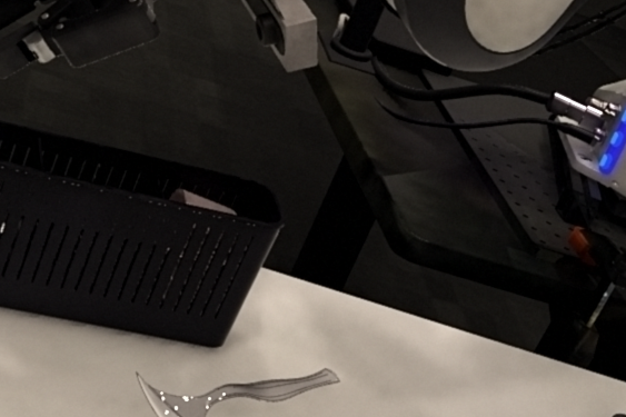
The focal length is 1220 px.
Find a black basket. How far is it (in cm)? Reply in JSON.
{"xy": [62, 256], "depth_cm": 82.2}
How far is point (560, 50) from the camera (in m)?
1.895
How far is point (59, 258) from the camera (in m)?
0.823
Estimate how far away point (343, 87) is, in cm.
137.3
